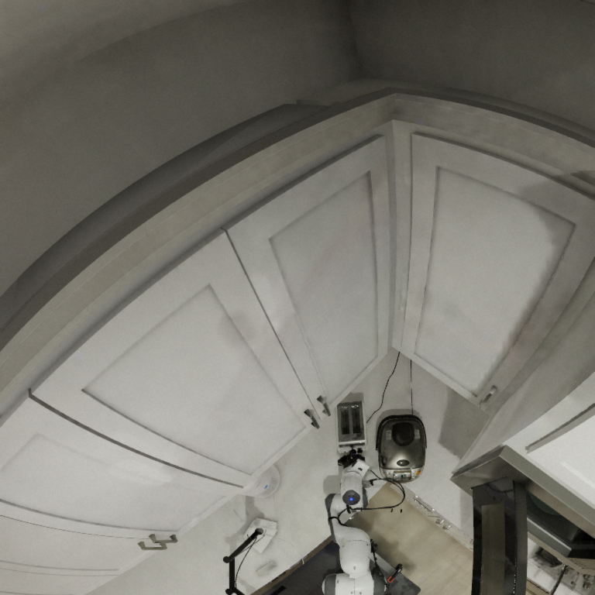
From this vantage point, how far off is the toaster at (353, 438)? 1.322 m
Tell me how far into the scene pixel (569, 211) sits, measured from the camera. 0.359 m
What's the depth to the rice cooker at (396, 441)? 1.241 m
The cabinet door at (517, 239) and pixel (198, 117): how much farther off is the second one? 0.100 m
